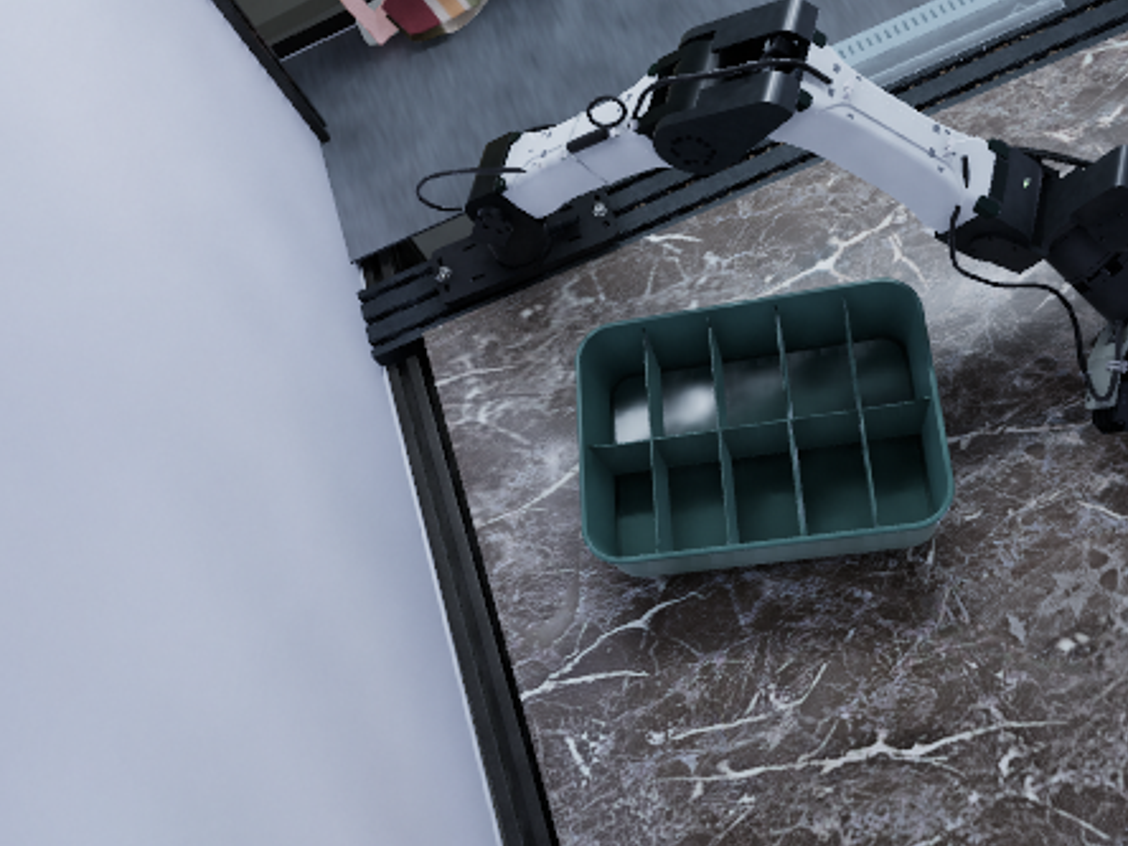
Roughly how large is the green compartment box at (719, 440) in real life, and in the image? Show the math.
Real span ~ 31.5 cm
Endpoints: (579, 464), (939, 404)
Span in pixels = sqrt((939 - 579)**2 + (464 - 404)**2) = 365 px
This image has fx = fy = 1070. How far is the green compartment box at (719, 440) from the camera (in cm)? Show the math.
Depth = focal length * real span / span in pixels = 1070 * 31.5 / 365 = 92.3 cm
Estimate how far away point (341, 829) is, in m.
0.688
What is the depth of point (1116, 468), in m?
0.911
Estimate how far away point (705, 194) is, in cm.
111.3
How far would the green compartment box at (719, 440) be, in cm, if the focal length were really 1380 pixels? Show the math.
Depth = focal length * real span / span in pixels = 1380 * 31.5 / 365 = 119.1 cm
